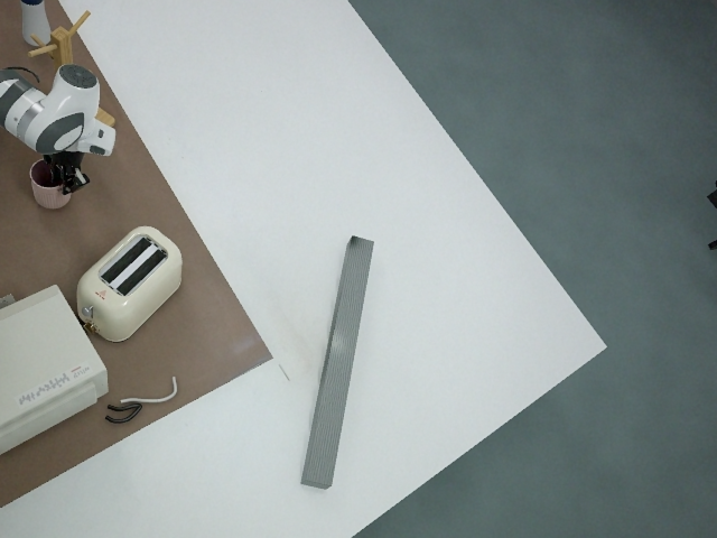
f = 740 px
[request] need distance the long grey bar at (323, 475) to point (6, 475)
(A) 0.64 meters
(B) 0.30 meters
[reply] A
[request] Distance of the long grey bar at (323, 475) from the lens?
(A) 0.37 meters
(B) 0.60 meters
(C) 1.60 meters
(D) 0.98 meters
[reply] C
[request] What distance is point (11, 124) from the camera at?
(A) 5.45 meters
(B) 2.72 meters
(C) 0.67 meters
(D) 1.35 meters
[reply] D
